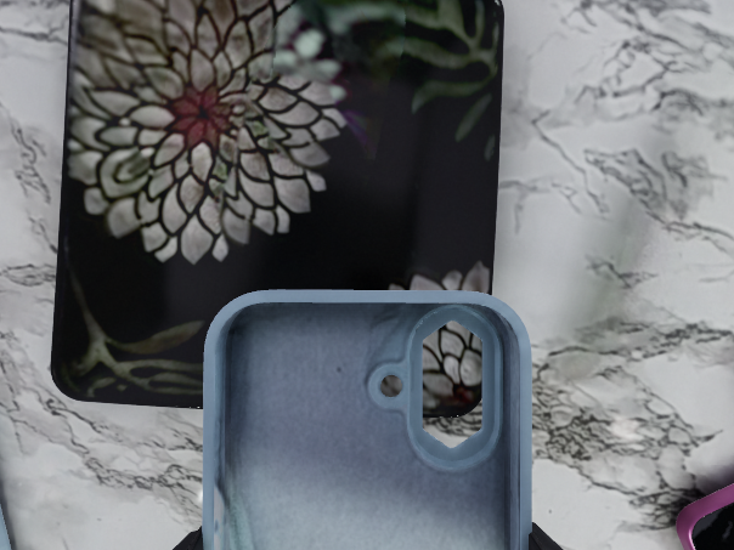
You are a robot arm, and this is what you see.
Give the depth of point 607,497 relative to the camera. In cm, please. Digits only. 17.5
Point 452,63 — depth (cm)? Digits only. 16.7
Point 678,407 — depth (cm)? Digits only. 17.7
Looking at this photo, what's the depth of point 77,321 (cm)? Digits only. 15.4
